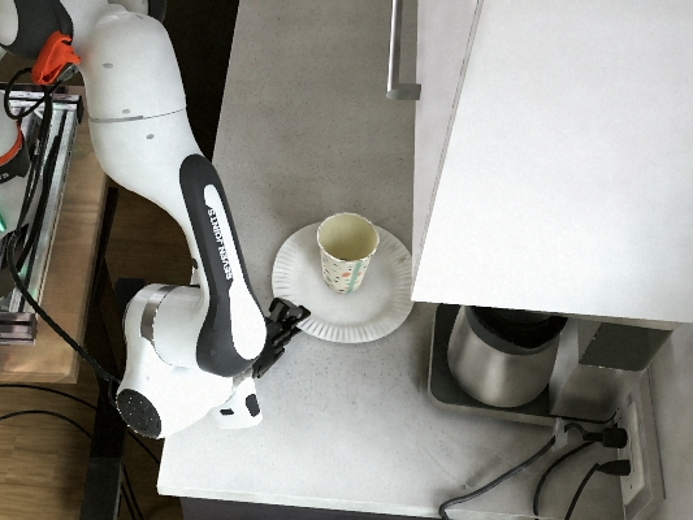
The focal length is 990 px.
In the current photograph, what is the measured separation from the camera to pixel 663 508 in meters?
1.262

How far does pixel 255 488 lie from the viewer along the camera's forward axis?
1.334 m

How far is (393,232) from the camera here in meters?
1.586

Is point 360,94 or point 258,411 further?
point 360,94

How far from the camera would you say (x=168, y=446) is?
1357 mm

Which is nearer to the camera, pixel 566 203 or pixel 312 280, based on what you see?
pixel 566 203

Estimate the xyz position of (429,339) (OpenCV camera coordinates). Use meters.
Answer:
(0.124, 0.119, 1.481)

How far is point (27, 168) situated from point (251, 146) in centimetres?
36.3

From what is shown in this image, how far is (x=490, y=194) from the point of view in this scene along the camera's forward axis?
2.597ft

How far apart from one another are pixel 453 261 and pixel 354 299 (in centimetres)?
64.3

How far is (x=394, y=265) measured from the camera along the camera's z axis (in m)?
1.539

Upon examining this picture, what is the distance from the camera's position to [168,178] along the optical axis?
1088 millimetres

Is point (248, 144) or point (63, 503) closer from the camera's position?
point (248, 144)

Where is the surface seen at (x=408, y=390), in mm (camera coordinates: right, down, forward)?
(90, 189, 1432)

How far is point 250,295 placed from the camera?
45.17 inches

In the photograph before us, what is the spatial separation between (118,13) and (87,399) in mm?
1466

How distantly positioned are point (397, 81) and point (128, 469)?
1530mm
